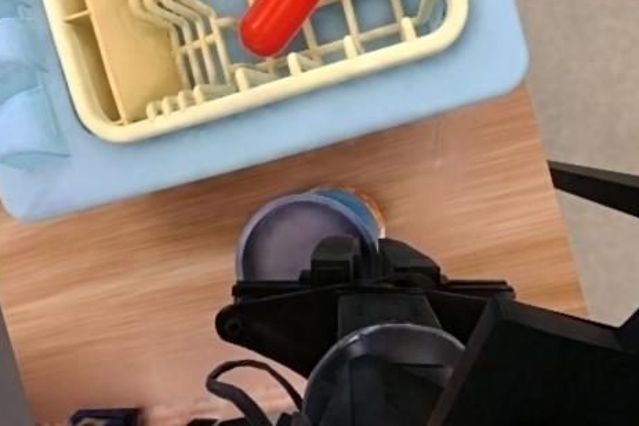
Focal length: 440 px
Question: What left/right and up/down correction puts the yellow dish rack at (145, 66) dead ahead of the jaws? Answer in a sentence.
Answer: In the plane perpendicular to the gripper's axis, the tool must move to align with the yellow dish rack at (145, 66) by 0.111 metres to the left and 0.094 metres up.

Question: From the wrist camera view, how far is the red toy food at (289, 10) from the fingertips? Answer in a sentence.
Answer: The Euclidean distance from the gripper fingertips to the red toy food at (289, 10) is 0.129 metres.

Question: How far is it, along the gripper's heading, from the fingertips to the yellow dish rack at (145, 66)? Answer in a sentence.
Answer: The axial distance from the jaws to the yellow dish rack at (145, 66) is 0.026 metres.

